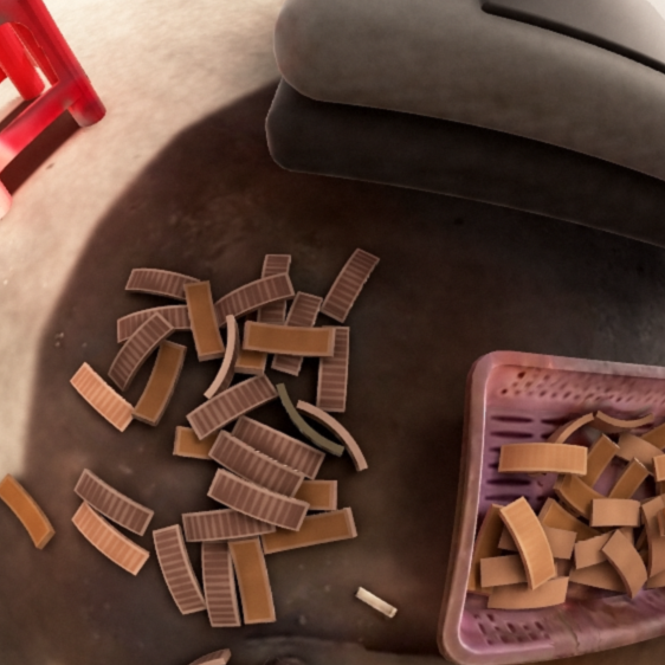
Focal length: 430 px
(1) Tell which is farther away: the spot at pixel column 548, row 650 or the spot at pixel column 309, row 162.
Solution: The spot at pixel column 309, row 162.
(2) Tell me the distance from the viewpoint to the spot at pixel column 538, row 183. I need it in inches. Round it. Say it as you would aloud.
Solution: Eleven inches.
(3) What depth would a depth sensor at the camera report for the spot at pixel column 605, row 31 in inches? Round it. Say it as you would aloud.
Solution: Eight inches.
